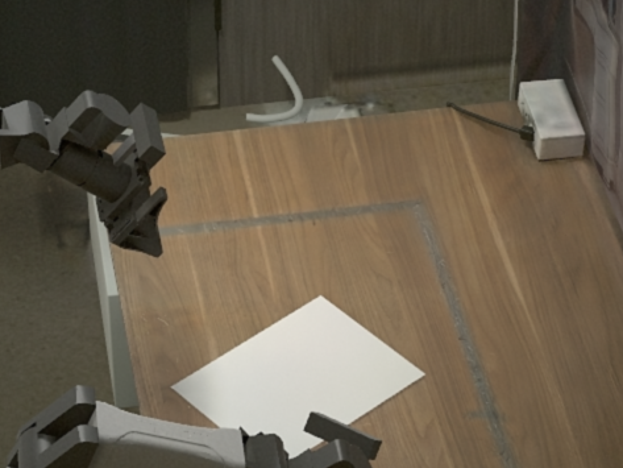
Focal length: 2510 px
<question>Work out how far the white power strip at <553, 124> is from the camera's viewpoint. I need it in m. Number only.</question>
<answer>3.81</answer>
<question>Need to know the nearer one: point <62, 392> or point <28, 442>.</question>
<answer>point <28, 442></answer>
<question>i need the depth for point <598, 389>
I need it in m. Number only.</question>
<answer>3.46</answer>
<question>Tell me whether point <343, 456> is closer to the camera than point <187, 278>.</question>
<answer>Yes.</answer>
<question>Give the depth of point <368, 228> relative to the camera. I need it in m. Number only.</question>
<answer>3.71</answer>
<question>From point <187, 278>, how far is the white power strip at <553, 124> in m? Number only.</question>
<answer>0.62</answer>
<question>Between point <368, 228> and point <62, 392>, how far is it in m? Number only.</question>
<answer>1.15</answer>
